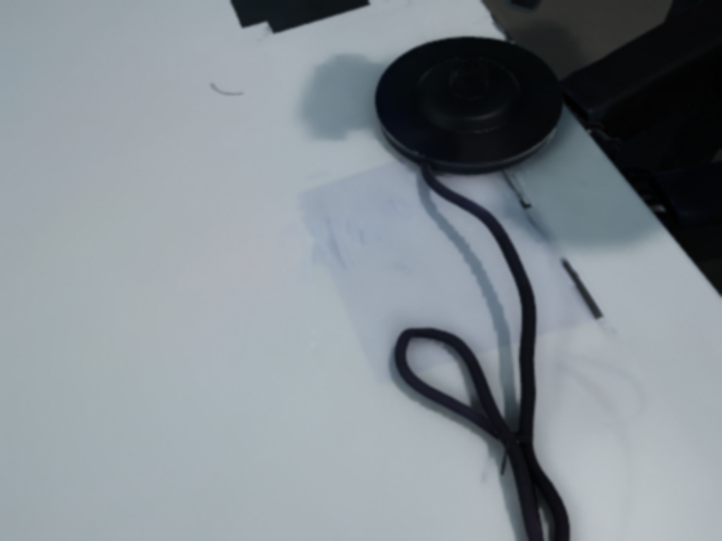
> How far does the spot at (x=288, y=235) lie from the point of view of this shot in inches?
Around 15.6 in.
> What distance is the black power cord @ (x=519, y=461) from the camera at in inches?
Around 11.2 in.
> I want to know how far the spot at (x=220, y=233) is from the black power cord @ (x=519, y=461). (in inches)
Around 10.1 in.
